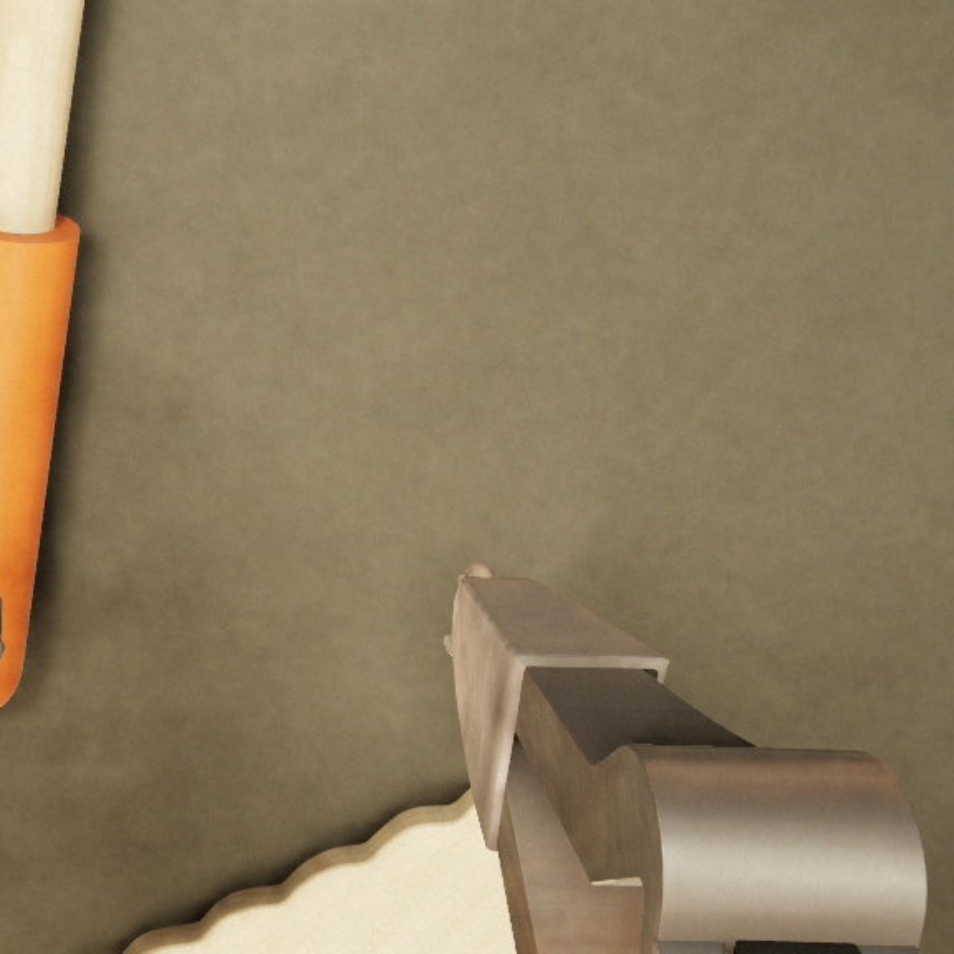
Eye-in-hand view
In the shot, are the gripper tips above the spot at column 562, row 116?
No.
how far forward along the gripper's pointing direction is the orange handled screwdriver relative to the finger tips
5.3 cm in the pointing direction.
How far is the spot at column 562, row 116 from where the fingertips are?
My estimate: 9.5 cm.
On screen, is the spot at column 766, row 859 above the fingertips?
No.
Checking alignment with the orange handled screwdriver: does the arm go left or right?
Should be left.
